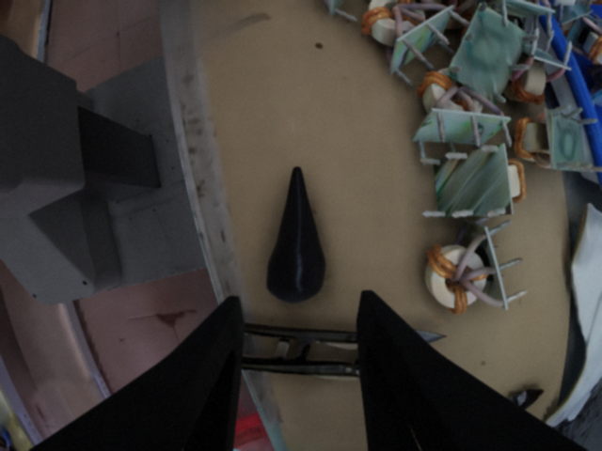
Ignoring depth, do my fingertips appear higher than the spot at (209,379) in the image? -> Yes.
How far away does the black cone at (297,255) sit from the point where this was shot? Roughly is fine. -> 11 cm.
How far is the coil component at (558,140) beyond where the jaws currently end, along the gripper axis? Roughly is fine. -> 4 cm.
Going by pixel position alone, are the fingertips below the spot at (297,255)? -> Yes.
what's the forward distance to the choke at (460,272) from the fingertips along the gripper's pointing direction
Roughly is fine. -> 2 cm.
